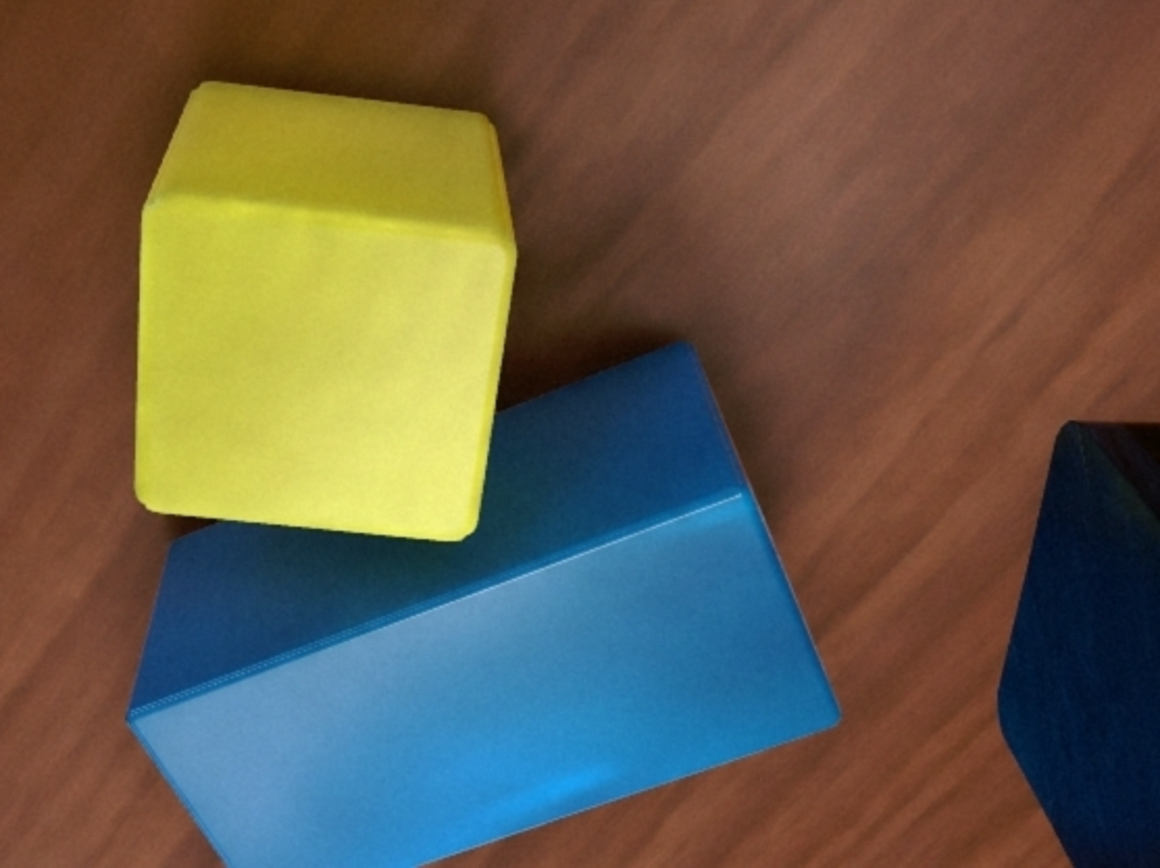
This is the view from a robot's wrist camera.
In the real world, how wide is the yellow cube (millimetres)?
28 millimetres.

